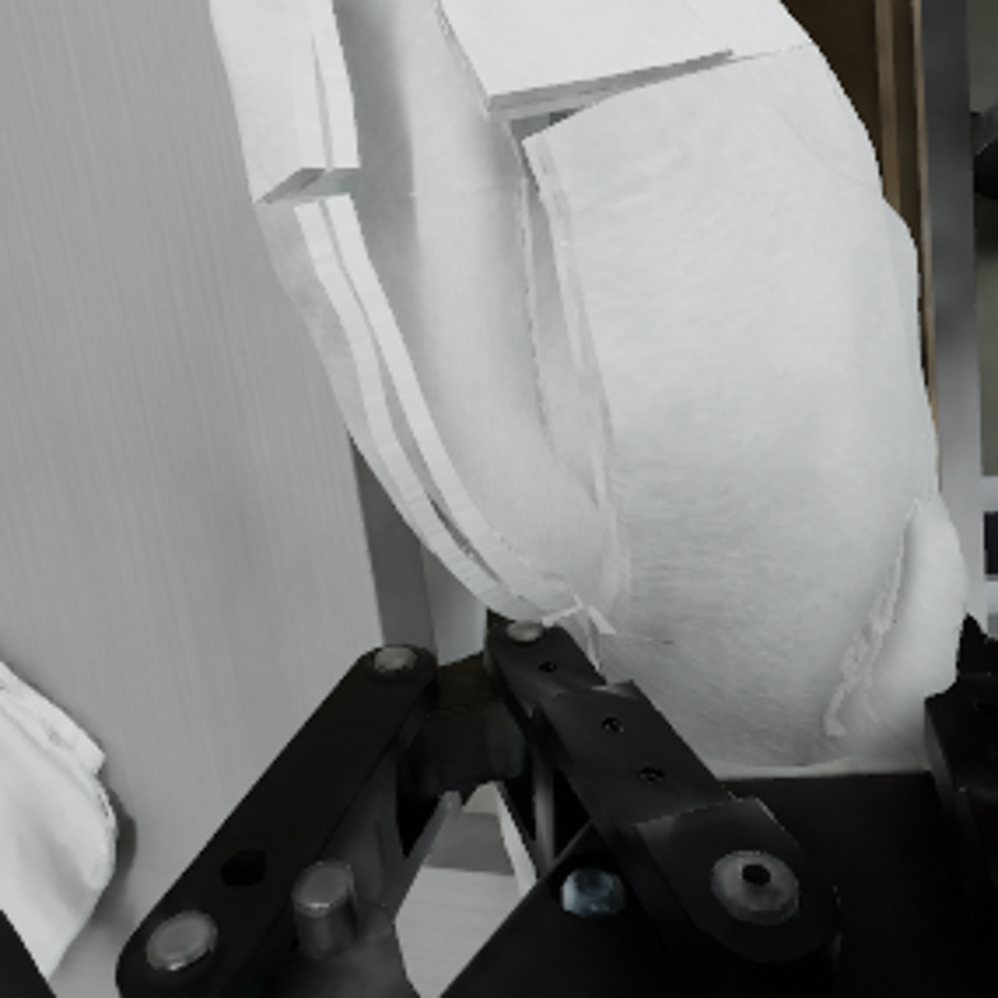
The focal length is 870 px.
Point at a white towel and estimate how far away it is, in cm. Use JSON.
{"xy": [565, 187], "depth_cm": 8.6}
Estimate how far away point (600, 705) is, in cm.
9.8
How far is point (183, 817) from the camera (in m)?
0.36
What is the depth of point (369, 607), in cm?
30.1
